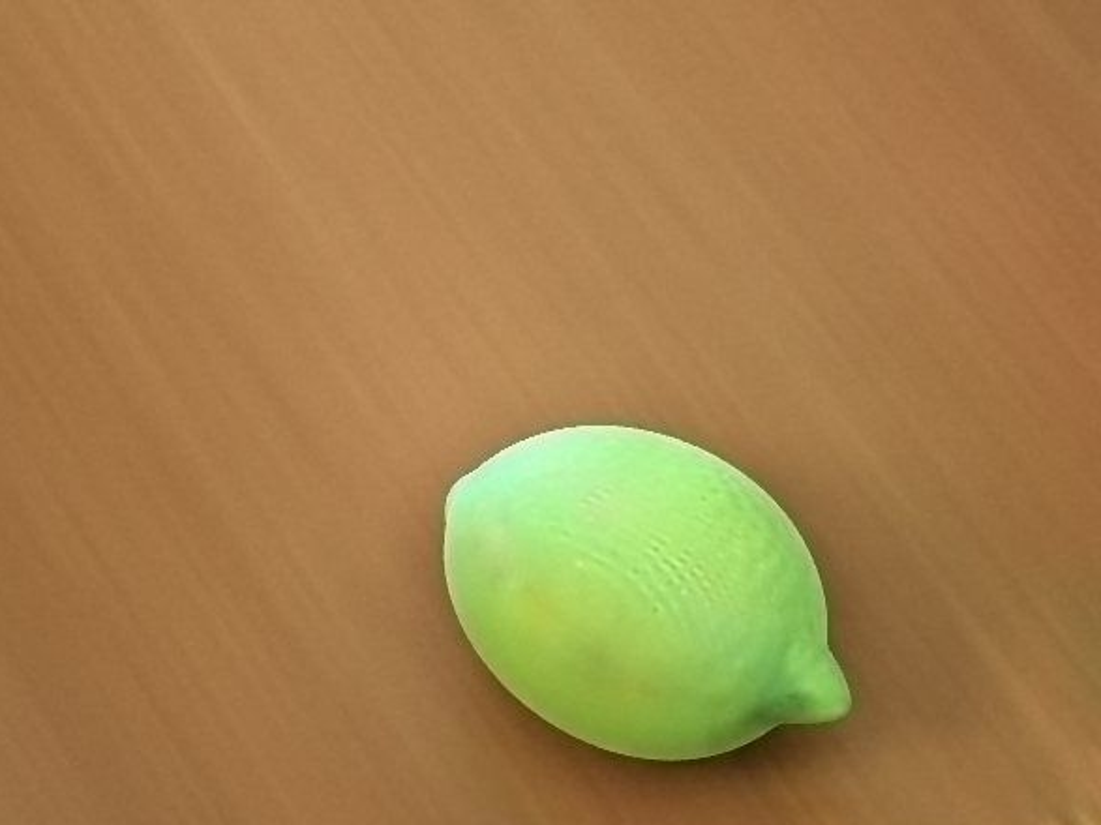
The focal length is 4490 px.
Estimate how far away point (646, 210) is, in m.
0.72
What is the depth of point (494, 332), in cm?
71.4
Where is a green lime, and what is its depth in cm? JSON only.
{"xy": [678, 585], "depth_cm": 63.7}
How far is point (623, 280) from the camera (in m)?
0.72
